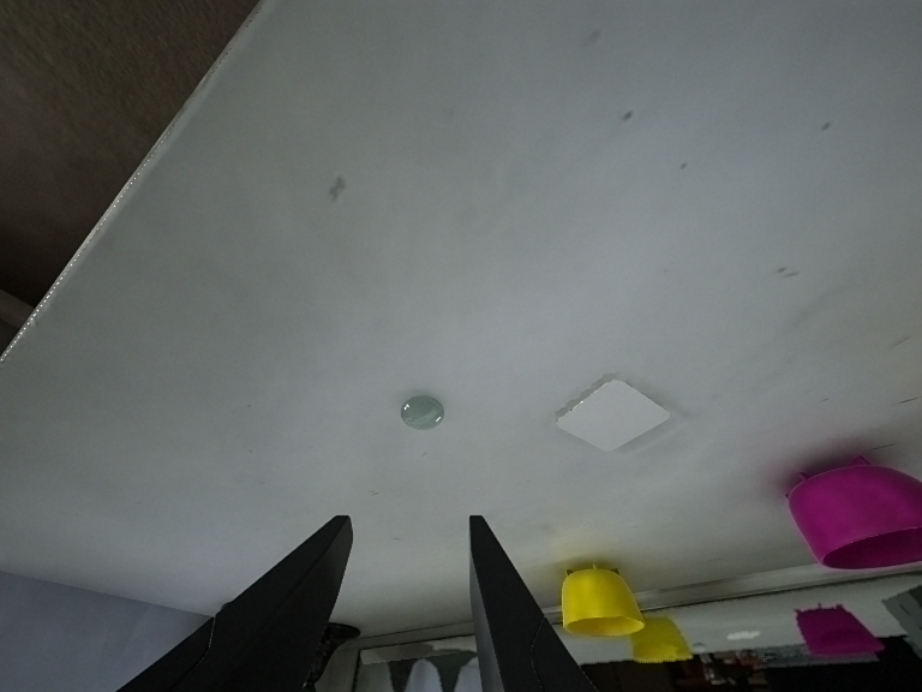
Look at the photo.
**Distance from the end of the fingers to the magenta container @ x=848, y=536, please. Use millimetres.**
Around 198 mm, I'd say.

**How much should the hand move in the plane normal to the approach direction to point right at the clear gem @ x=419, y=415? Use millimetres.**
You'd move 2 mm to the left and 11 mm up.

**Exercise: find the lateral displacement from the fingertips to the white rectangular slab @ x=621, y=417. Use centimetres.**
From here, 8.5 cm to the right.

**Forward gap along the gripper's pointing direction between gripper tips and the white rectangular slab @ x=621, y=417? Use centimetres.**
Approx. 4.9 cm.

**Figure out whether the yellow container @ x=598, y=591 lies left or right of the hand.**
Right, judging by the image.

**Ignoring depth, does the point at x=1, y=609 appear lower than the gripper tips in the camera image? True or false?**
True.

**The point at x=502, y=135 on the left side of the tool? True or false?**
false

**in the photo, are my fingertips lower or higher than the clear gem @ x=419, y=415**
The fingertips are lower in the photo.

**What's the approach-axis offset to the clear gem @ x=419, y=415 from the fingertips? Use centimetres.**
Close to 4.0 cm.

